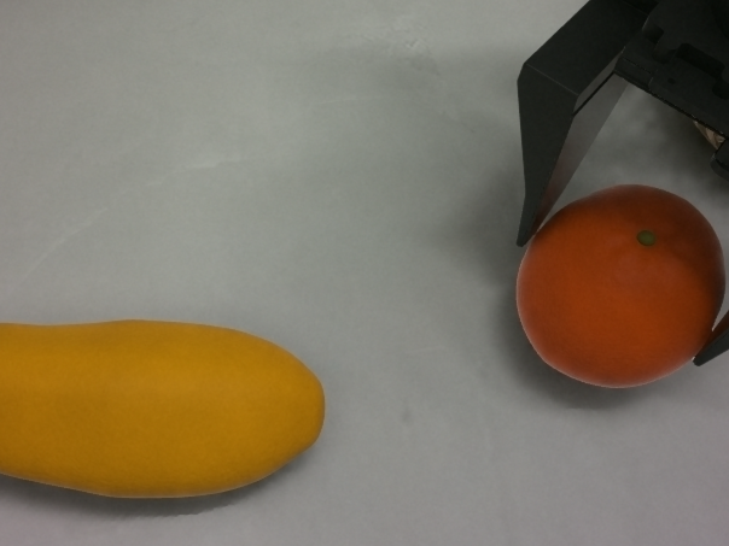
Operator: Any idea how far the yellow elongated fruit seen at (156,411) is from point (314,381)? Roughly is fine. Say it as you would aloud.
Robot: two inches
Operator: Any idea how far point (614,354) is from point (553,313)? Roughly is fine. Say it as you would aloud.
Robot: one inch
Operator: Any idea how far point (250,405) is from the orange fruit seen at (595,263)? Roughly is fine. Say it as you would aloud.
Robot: five inches
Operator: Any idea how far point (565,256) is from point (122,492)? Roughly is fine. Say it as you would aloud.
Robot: six inches
